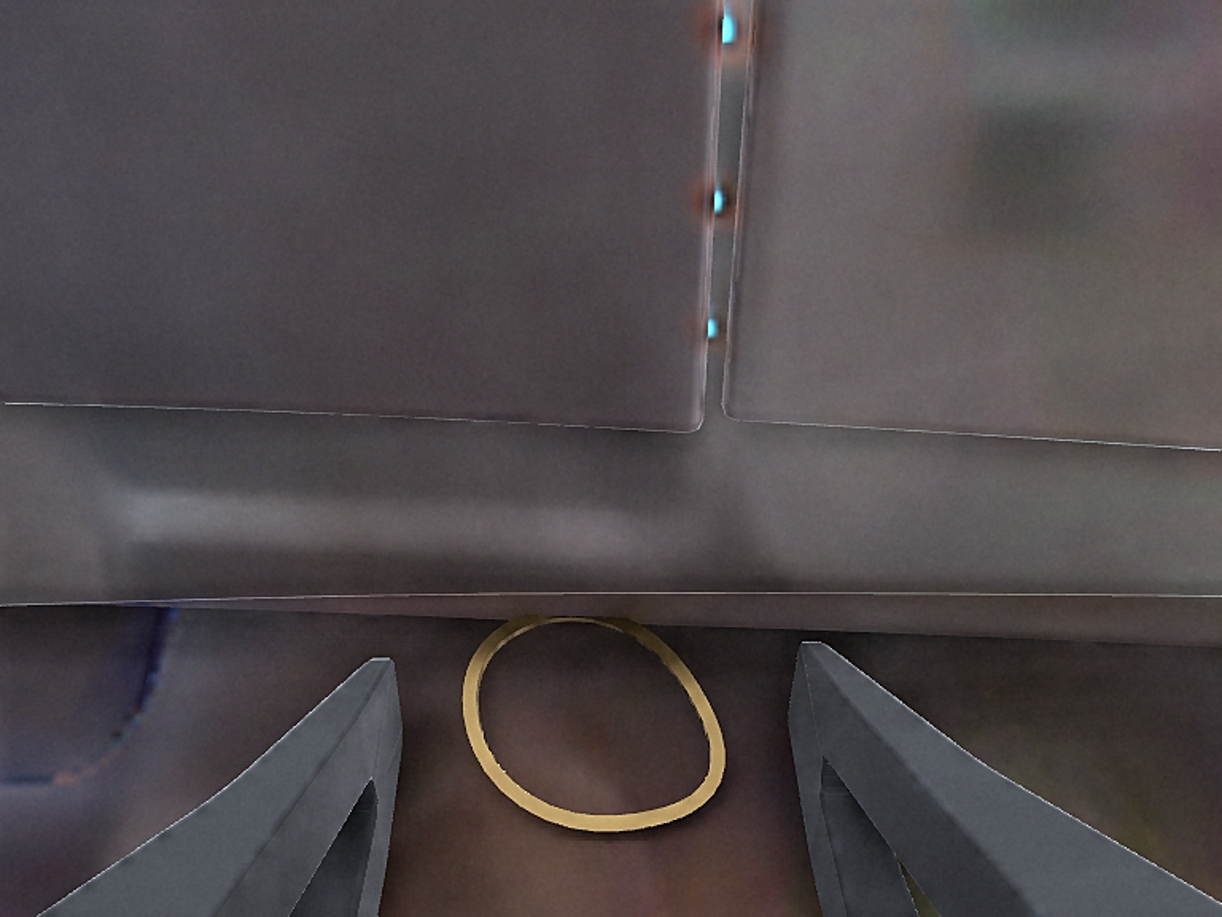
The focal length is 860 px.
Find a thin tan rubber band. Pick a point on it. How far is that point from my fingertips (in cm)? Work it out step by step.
Where the fingertips would meet: at (595, 688), depth ≈ 11.2 cm
Thin tan rubber band: at (594, 823), depth ≈ 10.8 cm
Forward = object depth − fingertip depth = 10.8 − 11.2 = -0.4 cm
Right of the fingertips ≈ 0.0 cm
Down from the fingertips ≈ 1.6 cm
Total distance = √(forward² + right² + down²) = √((-0.4)² + 0.0² + 1.6²) = 1.6 cm
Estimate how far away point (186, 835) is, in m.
0.069
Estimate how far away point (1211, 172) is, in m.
0.074
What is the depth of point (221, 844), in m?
0.068
